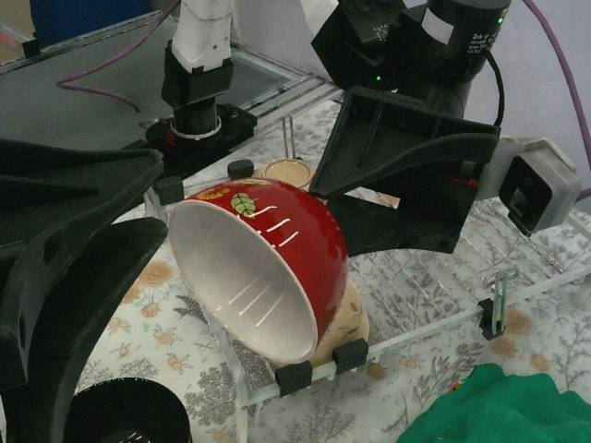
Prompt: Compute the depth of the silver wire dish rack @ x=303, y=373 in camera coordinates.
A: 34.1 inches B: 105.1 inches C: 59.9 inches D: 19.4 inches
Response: D

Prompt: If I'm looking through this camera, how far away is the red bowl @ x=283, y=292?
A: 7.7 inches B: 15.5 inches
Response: B

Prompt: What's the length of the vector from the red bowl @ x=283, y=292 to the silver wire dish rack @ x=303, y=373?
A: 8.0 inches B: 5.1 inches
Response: B

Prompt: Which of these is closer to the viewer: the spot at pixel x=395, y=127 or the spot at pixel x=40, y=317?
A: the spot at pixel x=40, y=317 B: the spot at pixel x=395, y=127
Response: A

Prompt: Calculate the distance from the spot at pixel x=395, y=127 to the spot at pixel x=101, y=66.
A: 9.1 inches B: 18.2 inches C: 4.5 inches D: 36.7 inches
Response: B

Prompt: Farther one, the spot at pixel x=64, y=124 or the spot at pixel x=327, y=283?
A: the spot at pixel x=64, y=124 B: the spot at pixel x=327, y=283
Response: A

